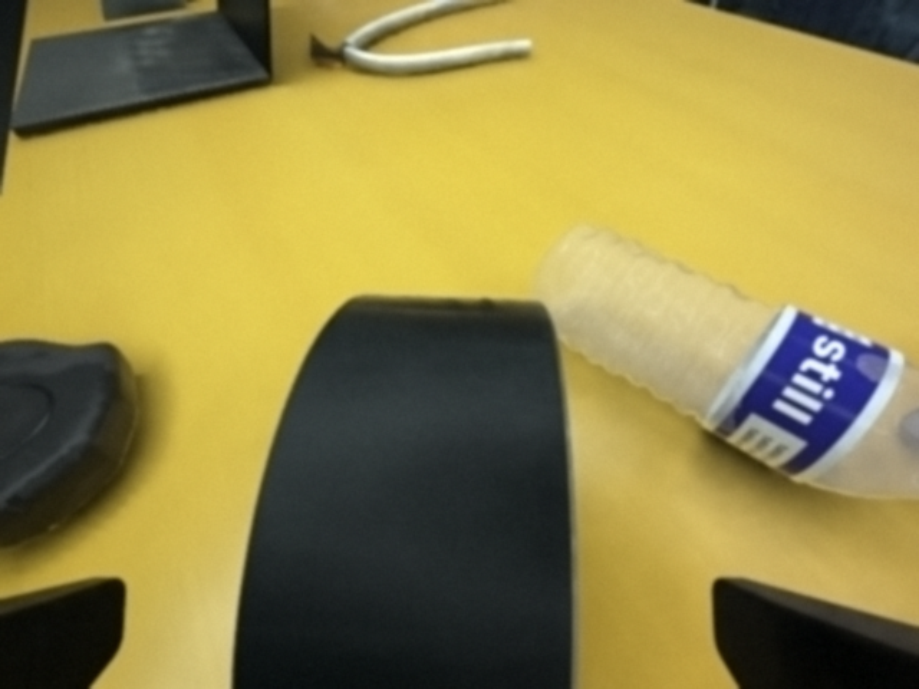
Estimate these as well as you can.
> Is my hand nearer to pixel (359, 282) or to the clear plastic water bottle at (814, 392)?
The clear plastic water bottle.
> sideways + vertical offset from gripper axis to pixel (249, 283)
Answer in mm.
130 mm to the left, then 97 mm up.
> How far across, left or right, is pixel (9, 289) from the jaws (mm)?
287 mm to the left.
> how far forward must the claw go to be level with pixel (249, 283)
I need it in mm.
About 209 mm.
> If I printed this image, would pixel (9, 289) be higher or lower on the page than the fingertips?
Higher.
